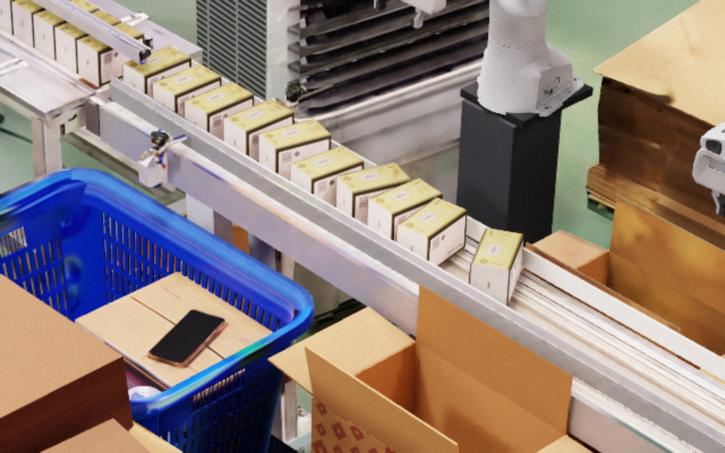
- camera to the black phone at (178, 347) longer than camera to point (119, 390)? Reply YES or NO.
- YES
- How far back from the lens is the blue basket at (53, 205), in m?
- About 4.49m
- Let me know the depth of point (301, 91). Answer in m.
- About 4.39m
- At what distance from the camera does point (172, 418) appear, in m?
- About 3.96m
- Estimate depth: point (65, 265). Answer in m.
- About 4.54m
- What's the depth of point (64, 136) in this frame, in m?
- About 5.10m
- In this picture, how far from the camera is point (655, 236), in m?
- About 4.09m
